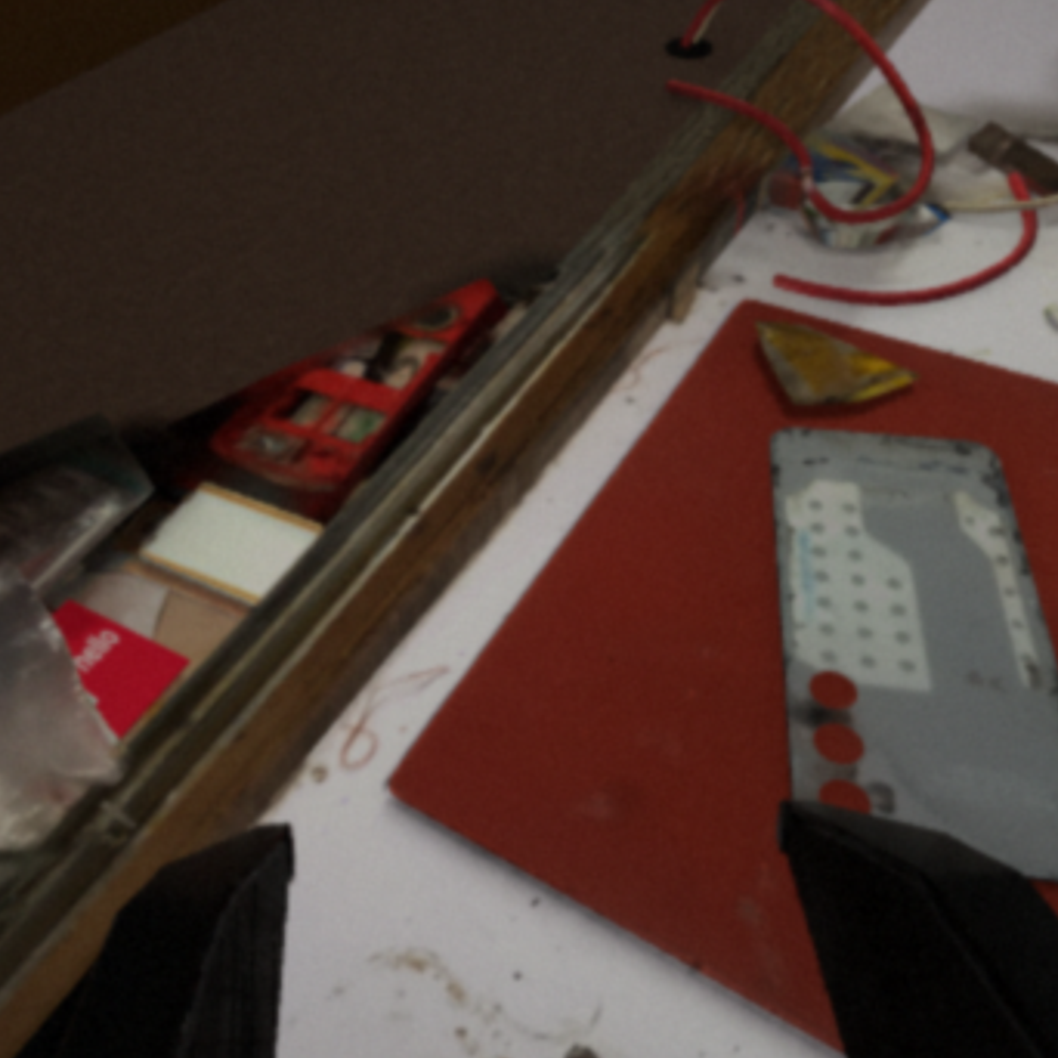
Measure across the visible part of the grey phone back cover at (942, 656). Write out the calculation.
Actual size: about 7.5 cm
Edge pixels: (783, 667), (1054, 649)
Size in pixels = sqrt((1054 - 783)^2 + (667 - 649)^2) = 272 px
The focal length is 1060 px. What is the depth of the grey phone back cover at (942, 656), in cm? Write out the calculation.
Depth = focal length * actual size / size in pixels = 1060 * 7.5 / 272 = 29.2 cm
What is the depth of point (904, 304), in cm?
41.6
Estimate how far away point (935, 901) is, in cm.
7.2
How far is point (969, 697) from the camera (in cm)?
28.6
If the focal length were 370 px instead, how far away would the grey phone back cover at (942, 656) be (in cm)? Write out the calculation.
Depth = focal length * actual size / size in pixels = 370 * 7.5 / 272 = 10.2 cm
